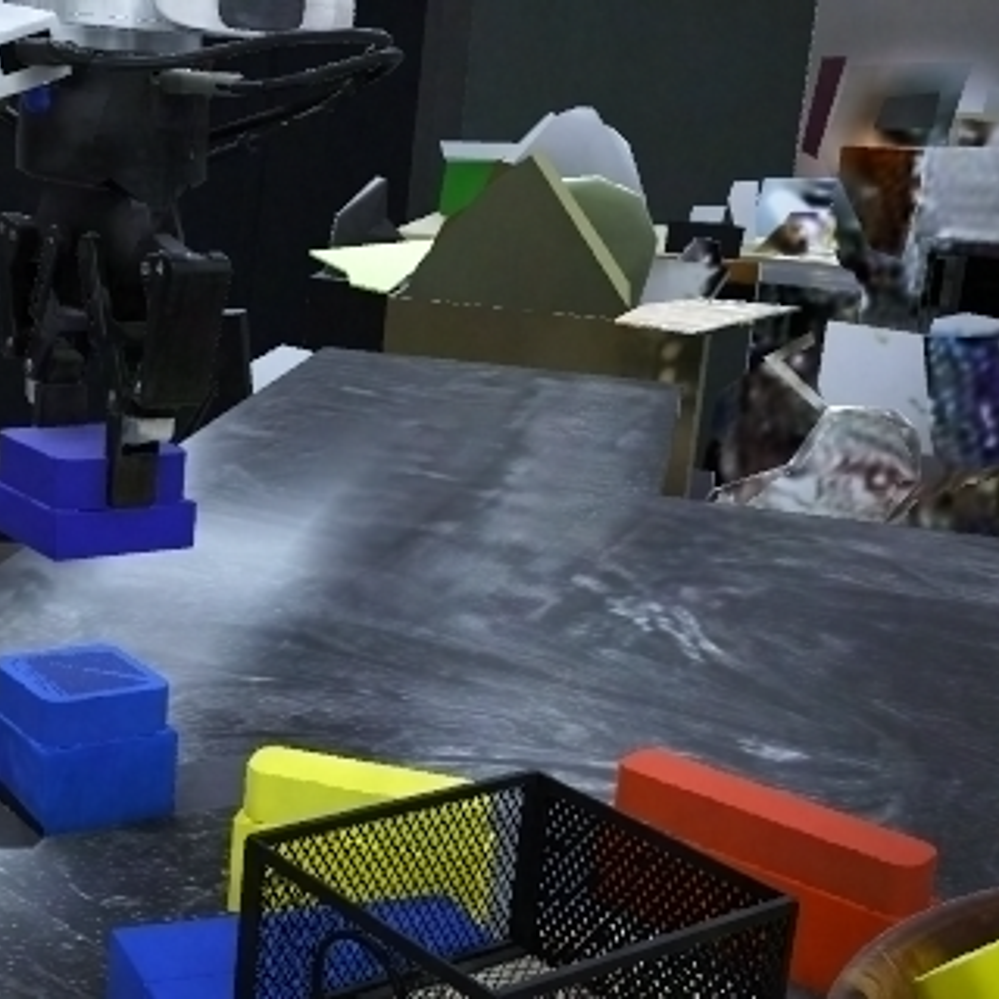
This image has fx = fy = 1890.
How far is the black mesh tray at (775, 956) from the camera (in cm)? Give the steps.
Physical span ≈ 14.1 cm
Edges: (240, 883), (764, 883)
Span in the image = 764 - 240 = 524 px
Depth = focal length * physical span / span in the image = 1890 * 14.1 / 524 = 50.9 cm
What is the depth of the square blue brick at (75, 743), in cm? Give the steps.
Physical span ≈ 8.0 cm
Edges: (63, 649), (87, 826)
Span in the image = sqrt((87 - 63)^2 + (826 - 649)^2) = 179 px
Depth = focal length * physical span / span in the image = 1890 * 8.0 / 179 = 84.5 cm
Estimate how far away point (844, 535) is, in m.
1.365
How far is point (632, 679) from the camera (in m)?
1.028
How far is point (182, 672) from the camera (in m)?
0.990
